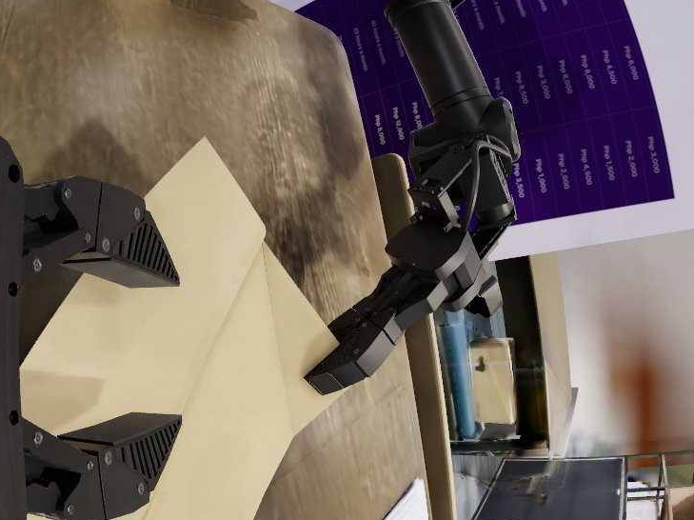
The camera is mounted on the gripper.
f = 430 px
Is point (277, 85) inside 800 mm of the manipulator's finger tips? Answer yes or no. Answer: yes
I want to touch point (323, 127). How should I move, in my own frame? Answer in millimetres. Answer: 71 mm right / 257 mm up / 260 mm forward
